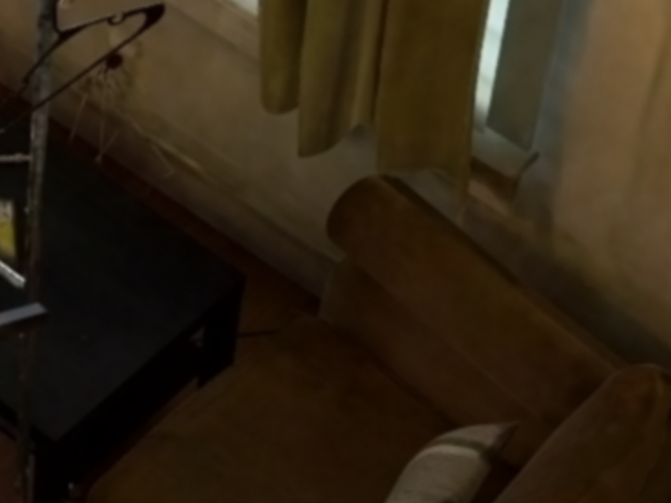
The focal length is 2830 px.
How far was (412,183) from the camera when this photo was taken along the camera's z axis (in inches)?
226.76

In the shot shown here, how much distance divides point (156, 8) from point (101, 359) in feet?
3.34

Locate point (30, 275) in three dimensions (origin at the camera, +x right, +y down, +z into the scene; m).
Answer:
(-0.534, 0.041, 4.959)

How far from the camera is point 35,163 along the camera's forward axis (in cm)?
473.2

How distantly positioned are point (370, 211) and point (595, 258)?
0.47 metres

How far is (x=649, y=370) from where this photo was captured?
5.00 meters

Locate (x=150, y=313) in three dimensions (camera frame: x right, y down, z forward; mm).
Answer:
(-359, 121, 5523)

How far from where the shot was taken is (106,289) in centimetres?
554.8

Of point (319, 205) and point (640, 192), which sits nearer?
point (640, 192)

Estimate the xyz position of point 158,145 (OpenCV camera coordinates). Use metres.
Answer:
(-0.389, -0.233, 6.209)

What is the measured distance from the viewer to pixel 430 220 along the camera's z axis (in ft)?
17.68

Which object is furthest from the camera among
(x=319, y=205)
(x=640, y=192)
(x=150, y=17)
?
(x=319, y=205)

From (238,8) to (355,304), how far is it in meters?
0.64

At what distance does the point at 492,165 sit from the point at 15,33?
56.64 inches

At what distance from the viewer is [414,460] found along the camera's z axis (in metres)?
5.23

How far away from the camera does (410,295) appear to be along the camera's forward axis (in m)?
5.37

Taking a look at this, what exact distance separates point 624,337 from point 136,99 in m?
1.28

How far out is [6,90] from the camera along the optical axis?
6456mm

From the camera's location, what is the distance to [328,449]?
17.615ft

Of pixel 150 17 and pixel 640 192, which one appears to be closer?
pixel 150 17

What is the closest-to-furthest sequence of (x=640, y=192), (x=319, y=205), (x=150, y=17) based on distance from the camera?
1. (x=150, y=17)
2. (x=640, y=192)
3. (x=319, y=205)

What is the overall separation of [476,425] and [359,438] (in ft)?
0.75
